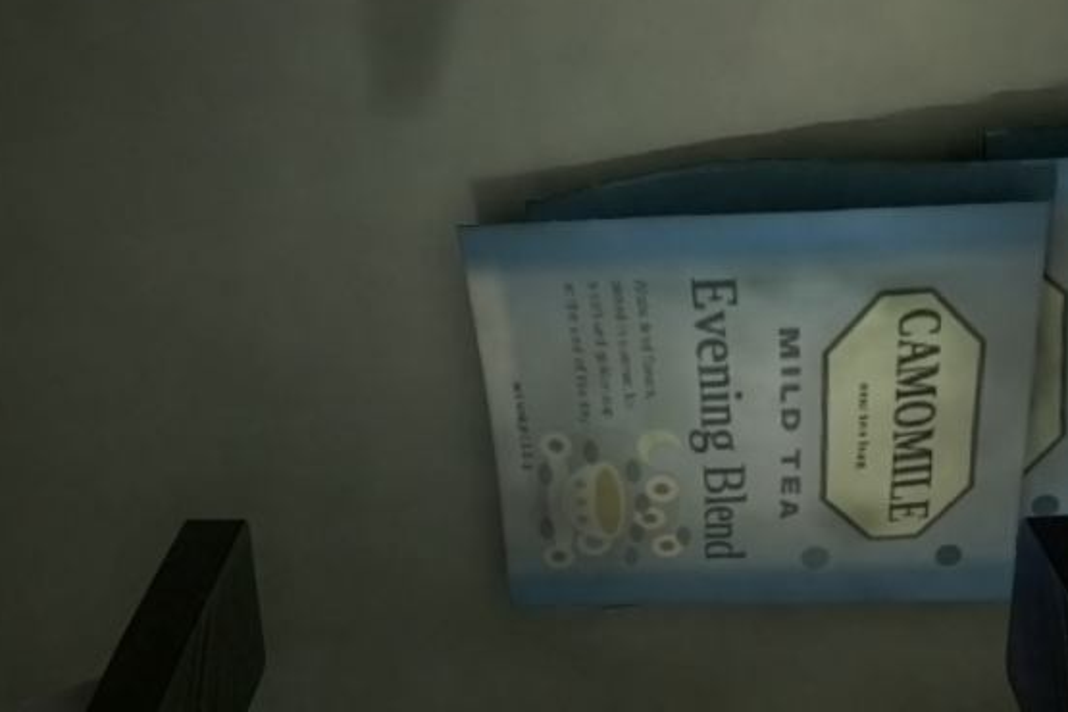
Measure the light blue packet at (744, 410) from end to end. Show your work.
True span ≈ 7.6 cm
Opposite edges: (490, 421), (1029, 399)
Span in pixels = sqrt((1029 - 490)^2 + (421 - 399)^2) = 539 px
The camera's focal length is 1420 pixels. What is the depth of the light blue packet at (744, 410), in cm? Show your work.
Distance from the camera = focal length * true span / span in pixels = 1420 * 7.6 / 539 = 20.0 cm
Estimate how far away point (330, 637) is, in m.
0.22
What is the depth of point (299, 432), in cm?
20.7
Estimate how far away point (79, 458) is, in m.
0.21
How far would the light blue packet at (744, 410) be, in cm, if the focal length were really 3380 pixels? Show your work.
Distance from the camera = focal length * true span / span in pixels = 3380 * 7.6 / 539 = 47.7 cm
